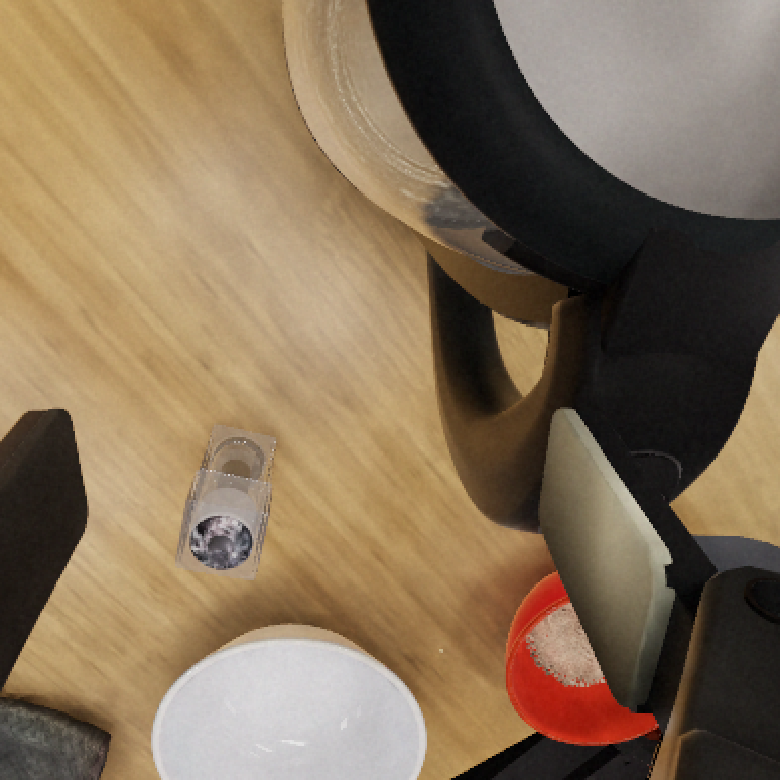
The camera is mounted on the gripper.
The small clear container is approximately 1.5 inches in width.
The red bowl located at (583,720) lies at roughly 15.8 inches from the camera.
From the red bowl located at (583,720) to the small clear container located at (244,480) it is 10.0 inches.
